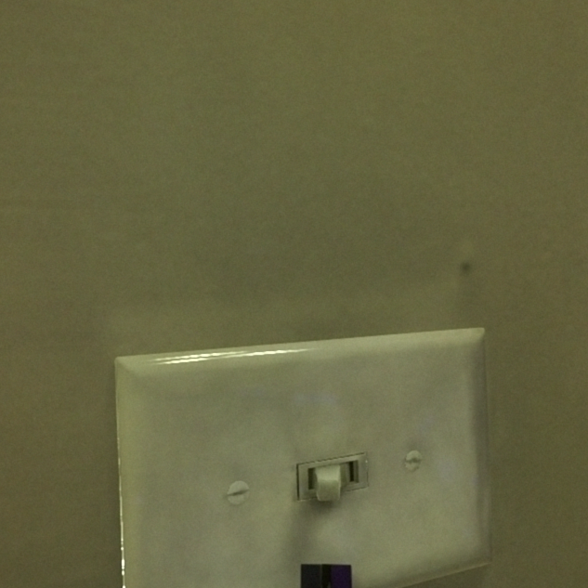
the light switch toggle located at column 326, row 476 observed depth ... 204 mm
direct distance the light switch toggle located at column 326, row 476–point column 335, row 291 ... 56 mm
farther from lens, point column 576, row 429 or point column 202, row 402 ... point column 576, row 429
depth to point column 163, row 76 ... 197 mm
point column 166, row 11 distance from lens ... 198 mm
est. distance point column 576, row 429 to point column 202, row 402 ... 150 mm
depth reading for point column 471, row 449 ... 237 mm
